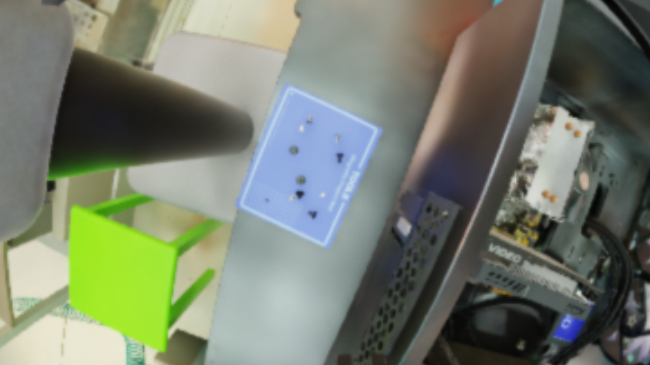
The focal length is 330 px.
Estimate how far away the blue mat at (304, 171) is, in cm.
35.0
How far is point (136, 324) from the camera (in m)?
0.725
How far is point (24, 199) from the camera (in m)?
0.147
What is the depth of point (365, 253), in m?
0.362
